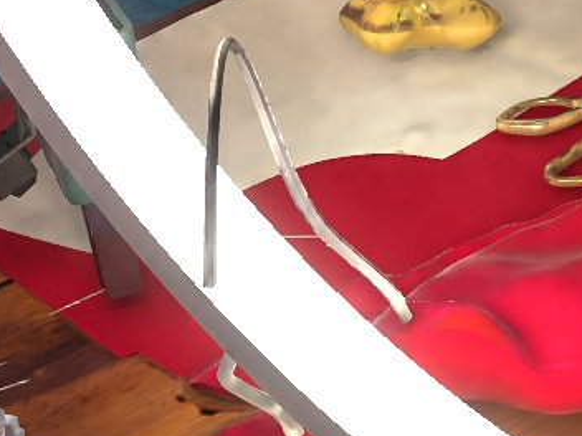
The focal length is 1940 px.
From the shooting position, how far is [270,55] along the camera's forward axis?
45.80 inches

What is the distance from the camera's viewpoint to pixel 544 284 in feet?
2.706

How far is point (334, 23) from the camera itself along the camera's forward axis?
1188 millimetres

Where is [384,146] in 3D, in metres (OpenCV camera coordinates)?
(0.051, -0.039, 1.054)

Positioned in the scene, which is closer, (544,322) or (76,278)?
(544,322)

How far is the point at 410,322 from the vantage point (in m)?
0.795

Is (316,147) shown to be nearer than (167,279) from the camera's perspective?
No

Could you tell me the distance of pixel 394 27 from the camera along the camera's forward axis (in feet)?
3.618

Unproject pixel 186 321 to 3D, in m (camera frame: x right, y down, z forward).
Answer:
(-0.051, 0.050, 0.940)

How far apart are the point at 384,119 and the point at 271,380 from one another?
0.440m

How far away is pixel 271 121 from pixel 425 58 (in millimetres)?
437

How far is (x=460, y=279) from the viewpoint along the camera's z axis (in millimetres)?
840

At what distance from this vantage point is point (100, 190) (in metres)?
0.668

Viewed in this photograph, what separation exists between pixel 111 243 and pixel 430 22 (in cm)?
27.9

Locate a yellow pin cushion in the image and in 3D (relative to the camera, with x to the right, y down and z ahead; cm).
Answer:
[438, 27], at (8.5, -11.0, 111.4)

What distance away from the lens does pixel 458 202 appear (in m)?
1.000

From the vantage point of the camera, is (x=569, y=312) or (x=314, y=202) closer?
(x=569, y=312)

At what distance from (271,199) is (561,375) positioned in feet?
0.886
